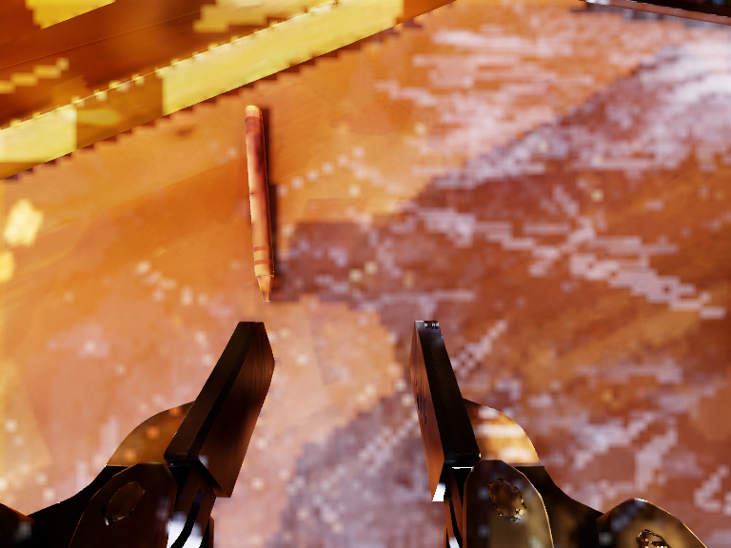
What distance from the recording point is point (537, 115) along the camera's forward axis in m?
0.13

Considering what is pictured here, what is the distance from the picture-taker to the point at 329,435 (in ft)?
0.38

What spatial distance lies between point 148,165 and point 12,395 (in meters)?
0.12

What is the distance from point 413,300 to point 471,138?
0.08 meters

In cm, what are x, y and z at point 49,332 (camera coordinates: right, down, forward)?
(-14.2, 2.6, 12.1)

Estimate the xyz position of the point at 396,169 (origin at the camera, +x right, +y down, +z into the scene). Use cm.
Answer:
(1.5, -5.0, 13.0)

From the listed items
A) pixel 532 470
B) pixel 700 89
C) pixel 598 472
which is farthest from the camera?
pixel 700 89

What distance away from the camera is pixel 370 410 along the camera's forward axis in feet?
0.38

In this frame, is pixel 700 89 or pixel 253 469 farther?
pixel 700 89

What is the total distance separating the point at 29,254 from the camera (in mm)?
126

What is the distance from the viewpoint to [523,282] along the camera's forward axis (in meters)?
0.12

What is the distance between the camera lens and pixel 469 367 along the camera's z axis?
0.388 feet

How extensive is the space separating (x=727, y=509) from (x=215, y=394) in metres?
0.20

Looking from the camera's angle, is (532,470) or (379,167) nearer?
(532,470)

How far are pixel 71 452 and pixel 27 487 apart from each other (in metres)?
0.02

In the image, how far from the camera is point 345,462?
0.373ft

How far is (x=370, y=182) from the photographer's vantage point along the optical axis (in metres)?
0.13

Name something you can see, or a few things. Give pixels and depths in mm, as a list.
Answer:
- crayon (265, 232): 119 mm
